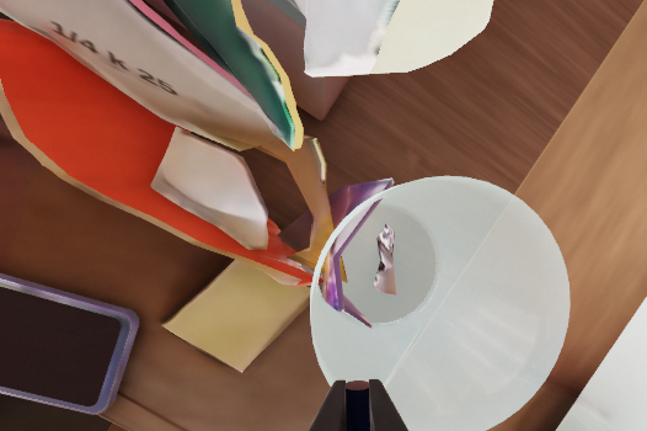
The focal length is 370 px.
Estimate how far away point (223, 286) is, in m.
0.279
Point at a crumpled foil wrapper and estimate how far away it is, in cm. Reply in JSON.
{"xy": [385, 280], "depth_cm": 28.6}
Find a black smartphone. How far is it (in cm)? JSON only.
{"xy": [23, 338], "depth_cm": 25.4}
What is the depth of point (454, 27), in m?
0.109
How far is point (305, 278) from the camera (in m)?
0.200
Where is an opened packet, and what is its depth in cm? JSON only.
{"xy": [145, 102], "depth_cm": 20.0}
